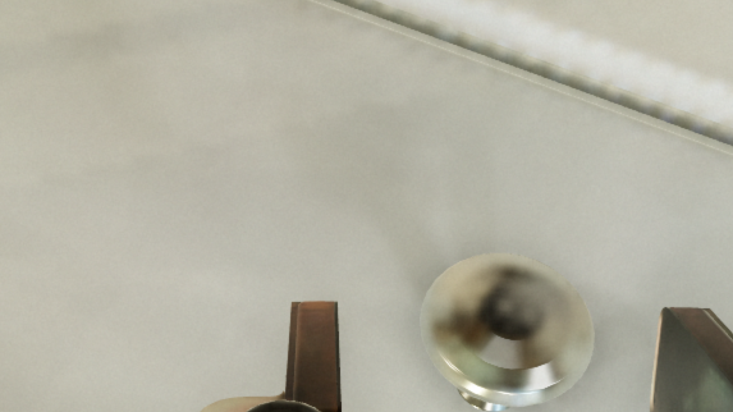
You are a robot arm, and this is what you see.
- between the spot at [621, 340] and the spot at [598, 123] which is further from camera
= spot at [598, 123]
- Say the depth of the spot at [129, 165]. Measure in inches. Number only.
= 9.2
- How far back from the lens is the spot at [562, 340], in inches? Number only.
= 7.3
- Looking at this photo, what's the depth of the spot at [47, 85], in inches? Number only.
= 9.7
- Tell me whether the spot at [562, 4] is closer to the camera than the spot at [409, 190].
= Nope
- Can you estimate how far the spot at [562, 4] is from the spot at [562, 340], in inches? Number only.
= 4.7
